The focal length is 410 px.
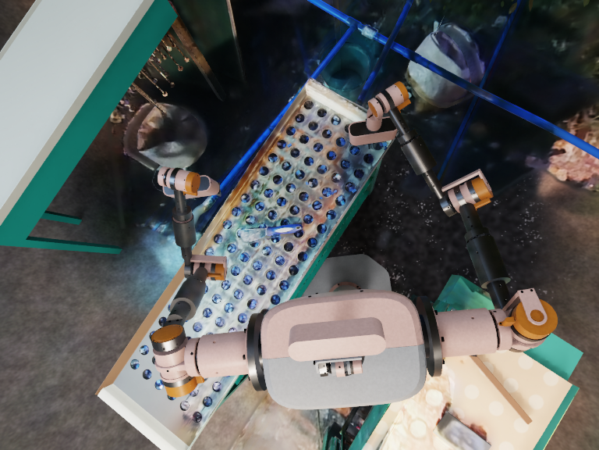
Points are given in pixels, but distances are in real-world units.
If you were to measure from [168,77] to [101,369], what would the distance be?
5.645 ft

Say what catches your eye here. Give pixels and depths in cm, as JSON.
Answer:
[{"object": "blue pipe", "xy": [358, 24], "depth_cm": 160.4}, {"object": "blue handled scraper", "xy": [256, 233], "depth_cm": 140.7}, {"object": "flat grey slab", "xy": [452, 428], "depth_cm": 122.8}]

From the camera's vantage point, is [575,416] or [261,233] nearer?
[261,233]

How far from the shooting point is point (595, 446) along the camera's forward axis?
1964 mm

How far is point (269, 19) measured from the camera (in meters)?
2.408

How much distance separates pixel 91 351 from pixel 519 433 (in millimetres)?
2127

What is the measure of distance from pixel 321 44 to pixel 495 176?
120.5 centimetres

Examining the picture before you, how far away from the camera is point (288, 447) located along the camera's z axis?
2130mm

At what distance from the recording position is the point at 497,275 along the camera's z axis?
0.947m

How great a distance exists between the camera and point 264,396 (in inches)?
85.51

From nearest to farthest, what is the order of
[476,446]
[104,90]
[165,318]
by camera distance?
1. [476,446]
2. [165,318]
3. [104,90]

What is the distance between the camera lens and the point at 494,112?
219.5cm

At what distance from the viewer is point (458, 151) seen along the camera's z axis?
219.5cm

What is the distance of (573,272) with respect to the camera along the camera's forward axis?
2.061m

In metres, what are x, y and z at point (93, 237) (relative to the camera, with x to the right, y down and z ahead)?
(-1.195, 0.070, 2.386)

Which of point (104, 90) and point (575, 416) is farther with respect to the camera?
point (575, 416)

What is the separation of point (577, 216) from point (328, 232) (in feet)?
4.898

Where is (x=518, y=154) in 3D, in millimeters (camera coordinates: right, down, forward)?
(1149, -371, 2156)
